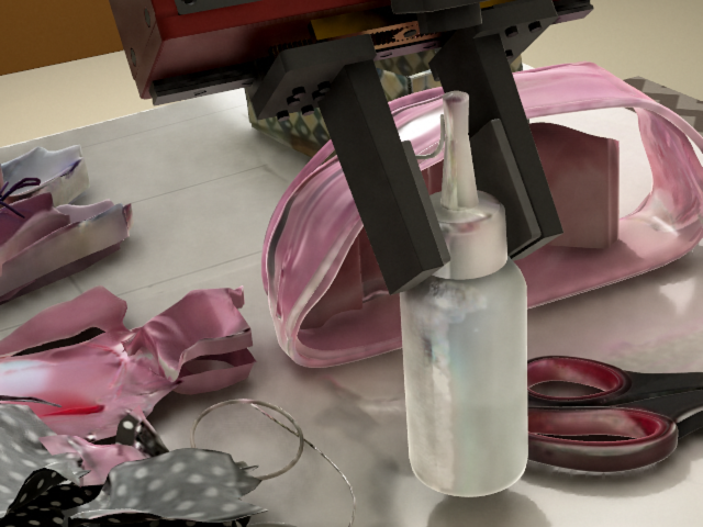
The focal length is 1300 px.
Width of the glue bottle @ <480, 423> greater than 0.02 m?

yes

Estimate the true distance between the scrap @ <178, 483> and the glue bottle @ <480, 423>. Give it in m. Tell me briefly.

0.092 m or so.

Range to the glue bottle @ <480, 423>? Give it in m. Tell me briefly.

0.386 m.

